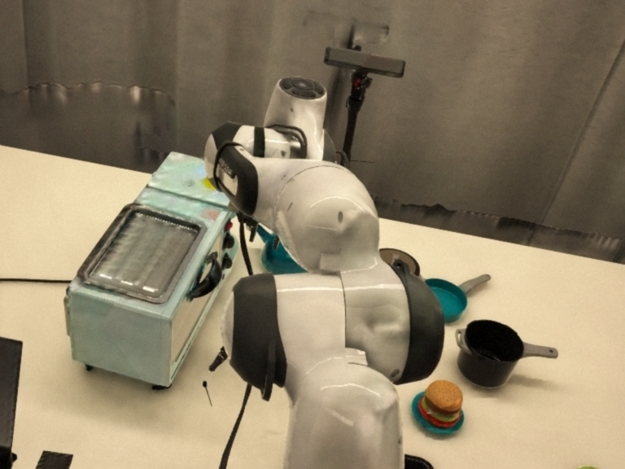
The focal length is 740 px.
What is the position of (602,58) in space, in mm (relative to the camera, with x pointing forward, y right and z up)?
(1736, 683, 415)

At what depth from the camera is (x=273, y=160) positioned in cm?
86.4

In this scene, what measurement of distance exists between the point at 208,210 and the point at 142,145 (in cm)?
69.1

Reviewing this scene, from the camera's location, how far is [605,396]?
1.466 metres

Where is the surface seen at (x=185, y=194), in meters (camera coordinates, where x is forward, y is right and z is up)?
(1.441, -0.249, 0.079)

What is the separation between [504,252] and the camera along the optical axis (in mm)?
1783

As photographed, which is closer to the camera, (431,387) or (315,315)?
(315,315)

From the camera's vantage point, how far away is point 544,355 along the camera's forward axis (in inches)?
56.09

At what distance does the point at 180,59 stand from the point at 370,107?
489mm

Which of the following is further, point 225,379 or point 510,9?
point 510,9

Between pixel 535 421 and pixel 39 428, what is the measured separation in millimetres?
893

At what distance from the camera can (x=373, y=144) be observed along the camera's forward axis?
1.905 m

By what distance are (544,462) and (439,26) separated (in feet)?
3.181

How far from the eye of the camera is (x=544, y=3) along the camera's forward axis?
1638 mm

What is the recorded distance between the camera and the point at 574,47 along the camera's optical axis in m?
1.722

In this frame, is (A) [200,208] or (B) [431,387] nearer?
(B) [431,387]

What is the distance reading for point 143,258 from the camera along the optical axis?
1.293 meters
